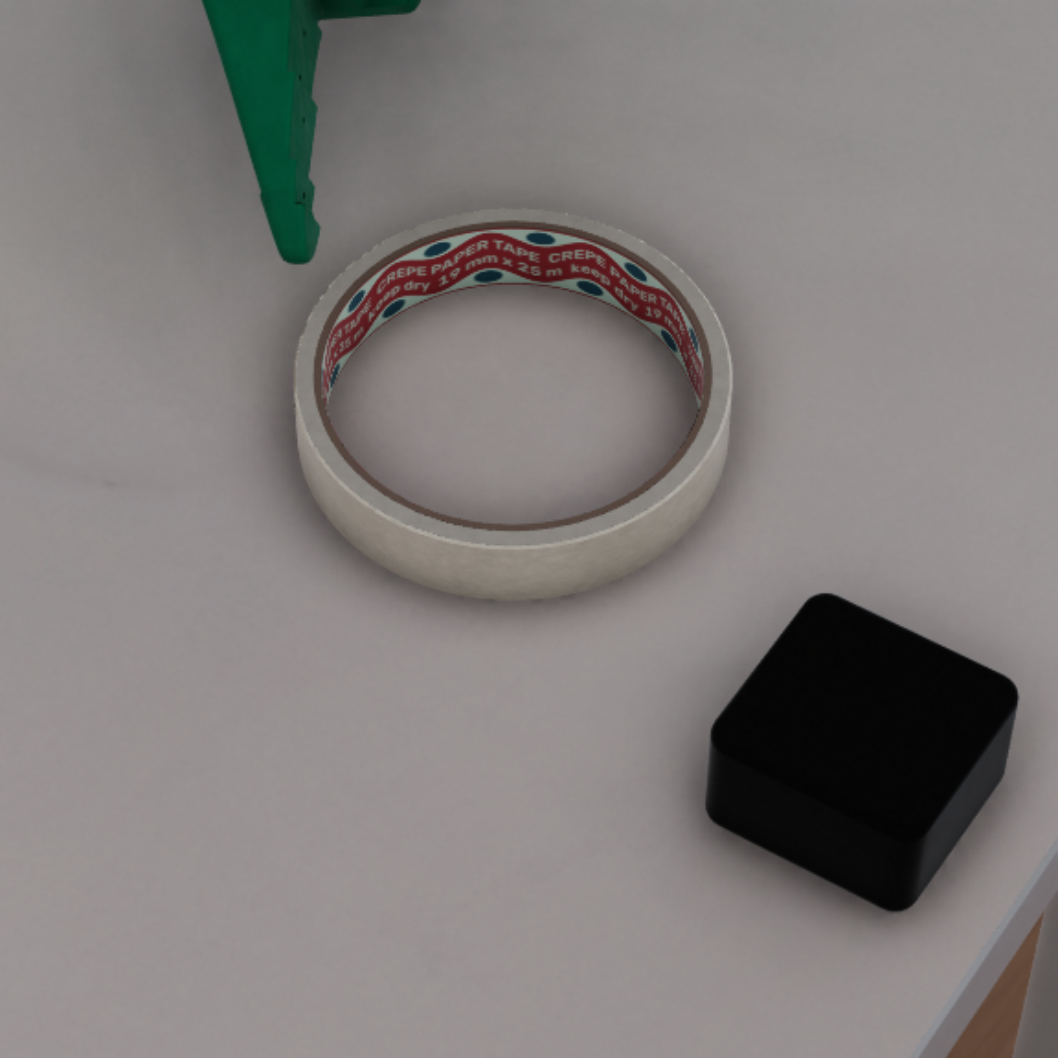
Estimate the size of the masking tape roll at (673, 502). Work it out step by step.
Physical size ≈ 9.0 cm
Edge pixels: (293, 405), (730, 405)
Apparent size = 730 - 293 = 437 px
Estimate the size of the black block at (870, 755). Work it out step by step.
Physical size ≈ 5.3 cm
Edge pixels: (739, 688), (978, 810)
Apparent size = √((978 - 739)² + (810 - 688)²) = 268 px
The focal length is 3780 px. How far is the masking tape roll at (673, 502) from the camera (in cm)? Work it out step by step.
Depth = focal length · physical size / apparent size = 3780 · 9.0 / 437 = 77.8 cm
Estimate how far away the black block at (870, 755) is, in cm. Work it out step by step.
Depth = focal length · physical size / apparent size = 3780 · 5.3 / 268 = 74.8 cm
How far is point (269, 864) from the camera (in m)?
0.738
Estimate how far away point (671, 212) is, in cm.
83.6
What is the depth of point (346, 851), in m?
0.739
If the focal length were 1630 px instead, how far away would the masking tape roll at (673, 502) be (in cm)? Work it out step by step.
Depth = focal length · physical size / apparent size = 1630 · 9.0 / 437 = 33.6 cm
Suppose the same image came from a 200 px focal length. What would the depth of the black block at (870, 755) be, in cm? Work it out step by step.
Depth = focal length · physical size / apparent size = 200 · 5.3 / 268 = 4.0 cm
